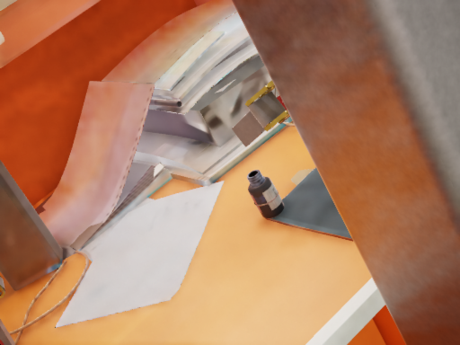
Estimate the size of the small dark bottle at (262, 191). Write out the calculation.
Real size ~ 5.2 cm
Edges: (250, 171), (277, 215)
Apparent size = sqrt((277 - 250)**2 + (215 - 171)**2) = 52 px
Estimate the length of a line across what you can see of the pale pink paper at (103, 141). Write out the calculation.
Real size ~ 23.6 cm
Edges: (62, 250), (126, 82)
Apparent size = sqrt((126 - 62)**2 + (250 - 82)**2) = 180 px
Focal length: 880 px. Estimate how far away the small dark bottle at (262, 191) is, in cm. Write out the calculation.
Distance = focal length * real size / apparent size = 880 * 5.2 / 52 = 88.0 cm
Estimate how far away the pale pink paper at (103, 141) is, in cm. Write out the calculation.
Distance = focal length * real size / apparent size = 880 * 23.6 / 180 = 115.4 cm
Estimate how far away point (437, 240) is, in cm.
49.8
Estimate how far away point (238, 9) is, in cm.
50.6
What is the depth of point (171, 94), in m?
1.076
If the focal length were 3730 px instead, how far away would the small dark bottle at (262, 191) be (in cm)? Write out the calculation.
Distance = focal length * real size / apparent size = 3730 * 5.2 / 52 = 373.0 cm
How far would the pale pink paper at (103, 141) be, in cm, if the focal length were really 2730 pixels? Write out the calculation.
Distance = focal length * real size / apparent size = 2730 * 23.6 / 180 = 357.9 cm
